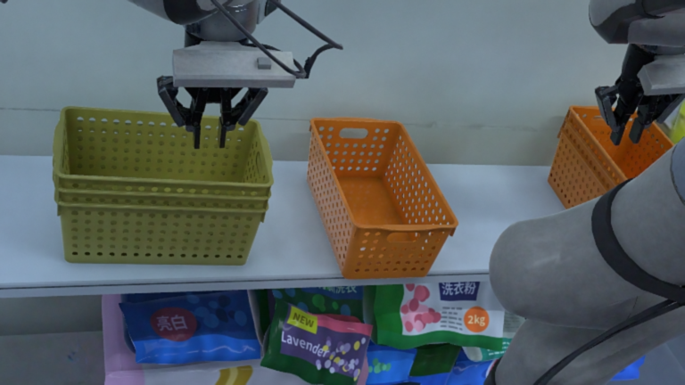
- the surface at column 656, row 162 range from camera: 71.4 cm
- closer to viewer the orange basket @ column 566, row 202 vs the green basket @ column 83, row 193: the green basket
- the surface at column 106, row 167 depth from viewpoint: 119.1 cm
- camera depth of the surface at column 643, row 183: 71.3 cm
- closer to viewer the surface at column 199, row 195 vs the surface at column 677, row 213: the surface at column 677, row 213
